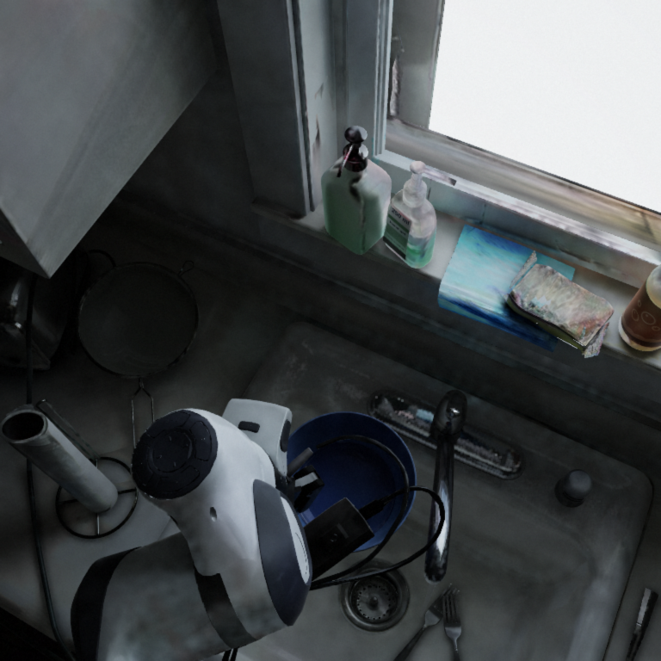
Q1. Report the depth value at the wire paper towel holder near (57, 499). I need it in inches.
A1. 43.0 in

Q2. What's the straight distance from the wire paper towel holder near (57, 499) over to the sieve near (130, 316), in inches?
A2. 12.5 in

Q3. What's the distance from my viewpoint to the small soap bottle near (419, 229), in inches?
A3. 35.0 in

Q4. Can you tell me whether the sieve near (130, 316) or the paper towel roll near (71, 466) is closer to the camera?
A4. the paper towel roll

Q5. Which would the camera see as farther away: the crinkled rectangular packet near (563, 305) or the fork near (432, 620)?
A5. the fork

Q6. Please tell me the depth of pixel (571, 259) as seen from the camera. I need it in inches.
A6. 37.7 in

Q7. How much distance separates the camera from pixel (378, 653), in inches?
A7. 45.7 in

